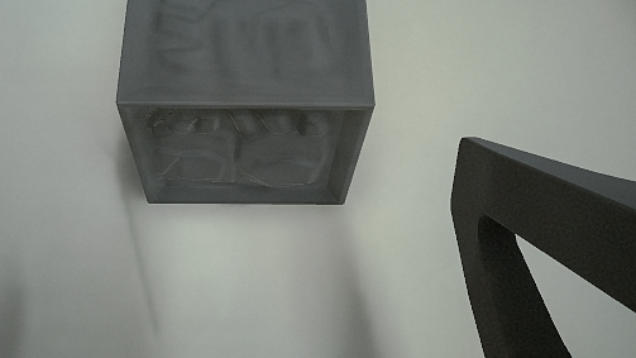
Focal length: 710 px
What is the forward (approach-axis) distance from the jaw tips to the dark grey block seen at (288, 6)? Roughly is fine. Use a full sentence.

The forward offset of the dark grey block seen at (288, 6) from the gripper's fingertips along the gripper's pointing direction is 2 inches.

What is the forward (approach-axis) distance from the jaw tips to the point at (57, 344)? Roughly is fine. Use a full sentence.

The forward offset of the point at (57, 344) from the gripper's fingertips along the gripper's pointing direction is 1 inch.

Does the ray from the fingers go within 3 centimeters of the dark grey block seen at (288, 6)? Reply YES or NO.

YES

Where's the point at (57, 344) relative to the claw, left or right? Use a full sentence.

Aligning the TCP with the point at (57, 344) requires a shift to the left.

